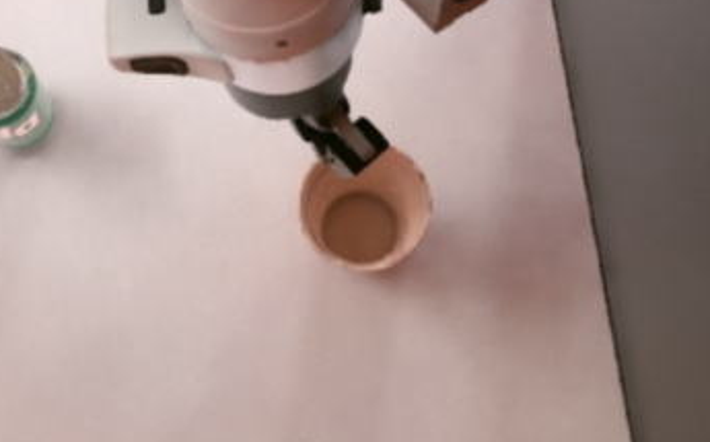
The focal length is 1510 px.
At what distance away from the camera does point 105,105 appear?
110.2 cm

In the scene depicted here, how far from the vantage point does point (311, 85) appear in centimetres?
76.0

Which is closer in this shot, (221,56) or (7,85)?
(221,56)

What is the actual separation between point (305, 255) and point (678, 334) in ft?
0.96

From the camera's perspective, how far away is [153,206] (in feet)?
3.58

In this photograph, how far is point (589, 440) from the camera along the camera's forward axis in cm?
107.7

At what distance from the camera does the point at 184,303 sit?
1.08 m

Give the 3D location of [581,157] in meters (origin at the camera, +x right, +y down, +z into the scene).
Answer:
(0.165, -0.047, 1.108)

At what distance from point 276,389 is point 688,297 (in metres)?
0.33

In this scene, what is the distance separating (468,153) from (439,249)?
0.07 m

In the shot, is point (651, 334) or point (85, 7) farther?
point (85, 7)

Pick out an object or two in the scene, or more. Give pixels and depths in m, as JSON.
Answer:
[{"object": "green can", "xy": [1, 81], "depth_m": 1.000}]

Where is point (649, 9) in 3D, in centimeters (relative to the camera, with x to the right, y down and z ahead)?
(16.8, -12.1, 86.7)

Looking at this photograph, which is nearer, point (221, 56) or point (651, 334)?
point (221, 56)

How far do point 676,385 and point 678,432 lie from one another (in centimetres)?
3.3

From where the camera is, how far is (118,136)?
1.10 metres

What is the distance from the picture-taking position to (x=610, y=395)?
3.551 feet

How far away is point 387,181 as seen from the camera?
104.3 cm
